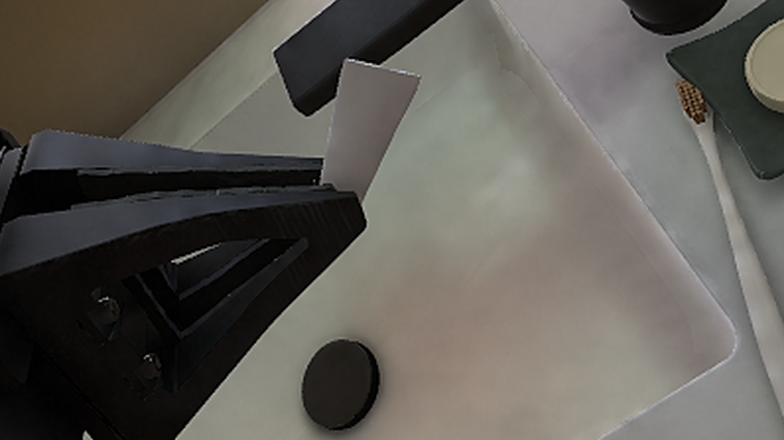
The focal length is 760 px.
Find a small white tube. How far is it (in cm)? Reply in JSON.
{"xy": [375, 91], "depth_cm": 17.5}
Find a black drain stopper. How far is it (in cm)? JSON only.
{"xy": [333, 366], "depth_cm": 57.9}
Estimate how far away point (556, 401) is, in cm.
48.0
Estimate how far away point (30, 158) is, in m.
0.191
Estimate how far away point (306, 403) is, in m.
0.583
